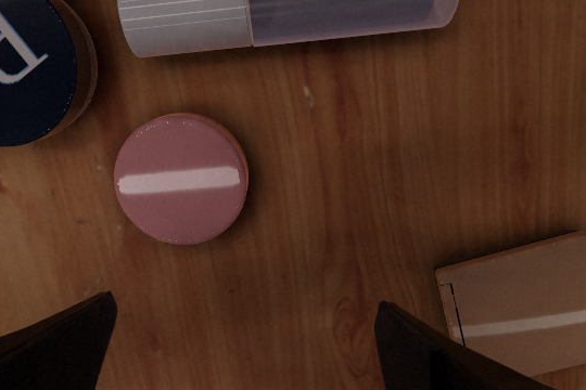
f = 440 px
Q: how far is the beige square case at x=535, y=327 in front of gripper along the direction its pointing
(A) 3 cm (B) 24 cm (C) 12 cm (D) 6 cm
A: (A)
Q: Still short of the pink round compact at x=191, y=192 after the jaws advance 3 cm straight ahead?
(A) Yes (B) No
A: (A)
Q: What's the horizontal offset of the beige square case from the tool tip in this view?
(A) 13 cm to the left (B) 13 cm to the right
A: (B)
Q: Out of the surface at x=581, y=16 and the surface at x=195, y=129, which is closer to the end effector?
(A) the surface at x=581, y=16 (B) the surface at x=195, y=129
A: (B)
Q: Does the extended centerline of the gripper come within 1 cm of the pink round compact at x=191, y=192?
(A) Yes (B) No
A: (B)
